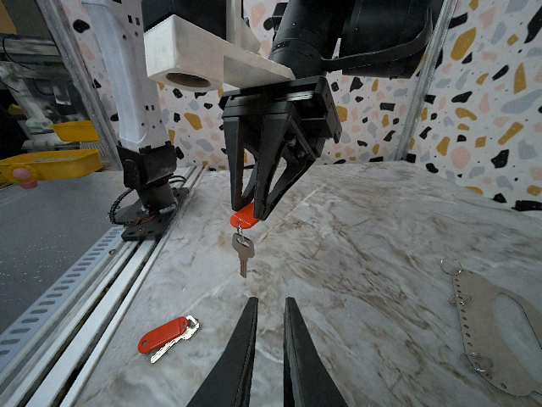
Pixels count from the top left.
> The grey key holder near 509,368 — depth?
1) 27.4cm
2) 17.7cm
2
> What's the horizontal offset of the grey key holder near 509,368 from the tool tip in this view?
1) right by 21.9cm
2) left by 21.9cm
1
> Is the surface at 115,69 less than 70cm from the gripper's fingertips?
1) No
2) Yes
2
> how much further does the gripper need to advance to be level with the surface at 288,84
1) 10.1cm
2) 5.9cm
3) 29.3cm
4) 17.2cm
1
> Give the two-axis move, ignoring depth, that centers the gripper on the surface at 288,84.
1) right by 1.0cm and down by 10.1cm
2) right by 1.0cm and up by 10.1cm
2
> How long is a straight line from the fingertips to the surface at 140,173?
1) 34.9cm
2) 51.5cm
1
